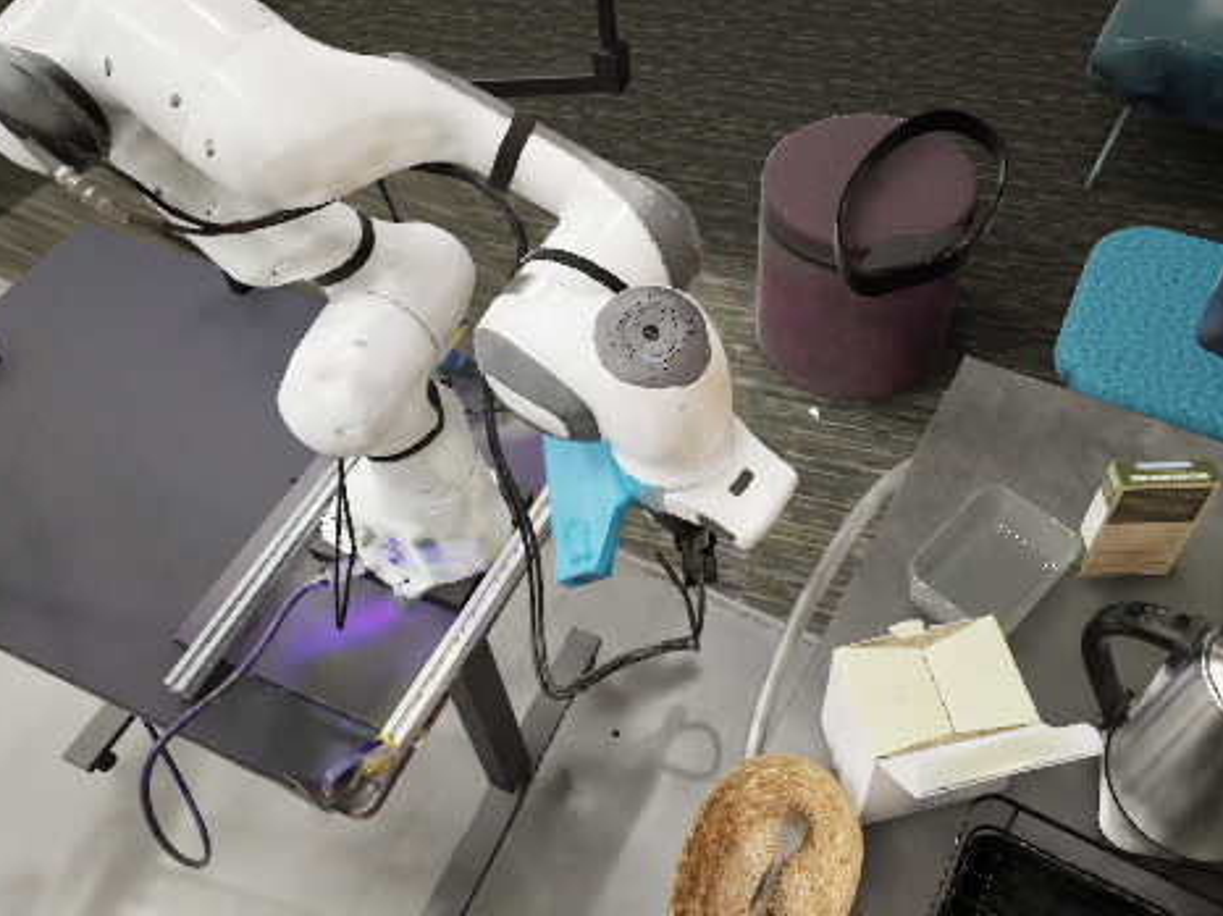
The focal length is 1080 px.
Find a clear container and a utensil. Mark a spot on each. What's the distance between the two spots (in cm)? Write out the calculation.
Clear container: at (1011, 560), depth ≈ 123.5 cm
Utensil: at (796, 833), depth ≈ 103.2 cm
Offset across the image ≈ 35.8 cm
Depth offset = 123.5 - 103.2 = 20.3 cm
Total distance = √(offset across the image² + depth offset²) = √(35.8² + 20.3²) = 41.2 cm
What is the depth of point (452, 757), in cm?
201.4
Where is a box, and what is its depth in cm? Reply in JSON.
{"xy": [1127, 528], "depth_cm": 115.3}
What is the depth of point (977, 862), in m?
1.017
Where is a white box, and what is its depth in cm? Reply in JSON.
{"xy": [946, 741], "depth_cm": 110.4}
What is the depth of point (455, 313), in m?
1.017
